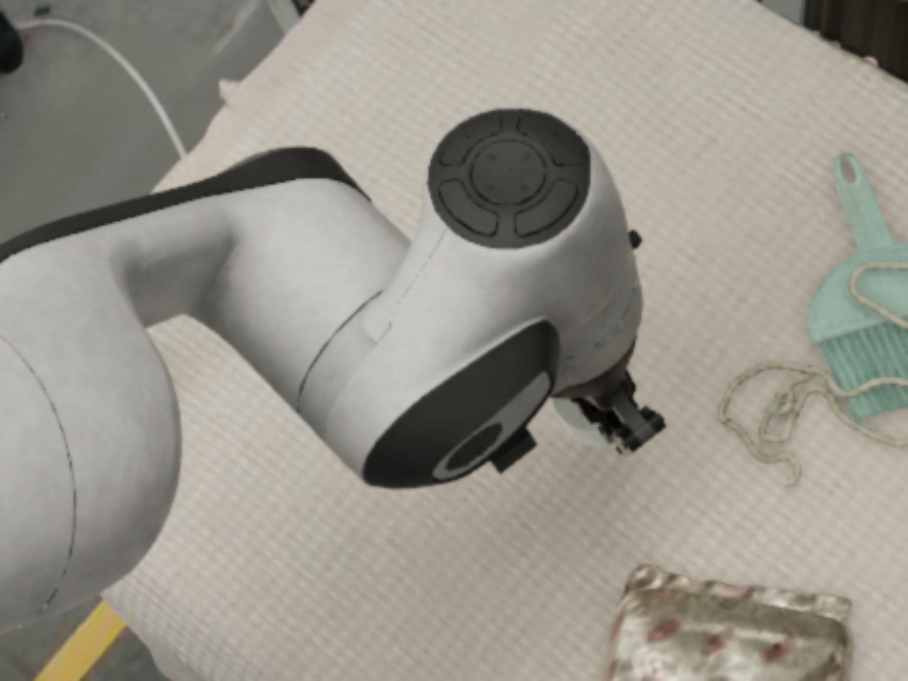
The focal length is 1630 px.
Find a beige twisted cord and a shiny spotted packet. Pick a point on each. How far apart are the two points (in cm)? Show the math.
Beige twisted cord: at (888, 314), depth ≈ 107.2 cm
Shiny spotted packet: at (710, 630), depth ≈ 103.8 cm
Offset across the image ≈ 23.9 cm
Depth offset = 107.2 − 103.8 = 3.4 cm
Total distance = √(offset across the image² + depth offset²) = √(23.9² + 3.4²) = 24.1 cm
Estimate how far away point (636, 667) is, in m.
1.04
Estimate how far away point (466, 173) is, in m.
0.69
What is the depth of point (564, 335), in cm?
76.2
